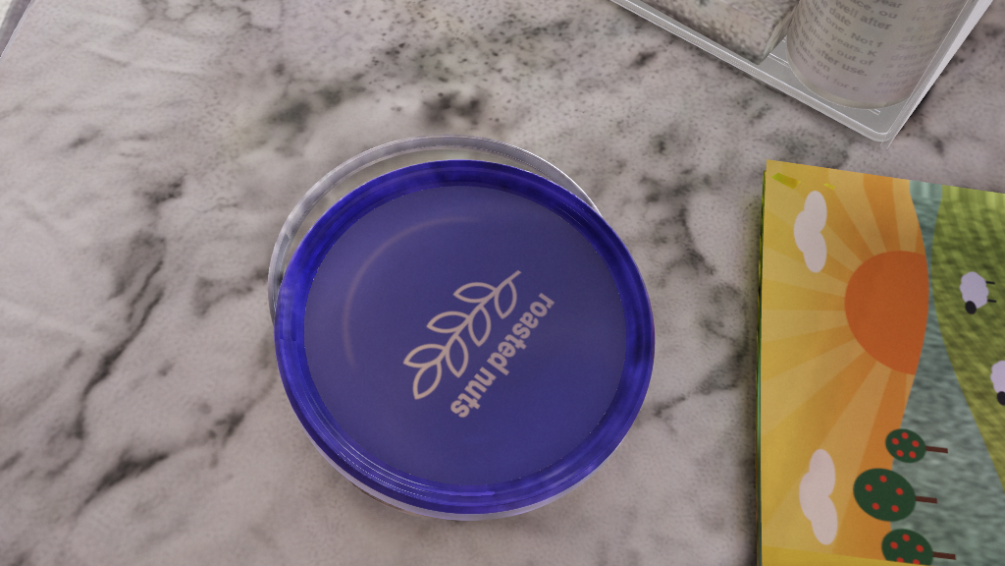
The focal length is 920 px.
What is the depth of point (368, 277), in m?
0.214
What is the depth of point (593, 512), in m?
0.259
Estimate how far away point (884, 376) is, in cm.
27.0
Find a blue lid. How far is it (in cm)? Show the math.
Location: (510, 314)
Opposite edges: (293, 254), (632, 423)
Size in pixels = sqrt((632 - 293)^2 + (423 - 254)^2) = 379 px
True size: about 8.6 cm
Distance from the camera = focal length * true size / size in pixels = 920 * 8.6 / 379 = 20.9 cm
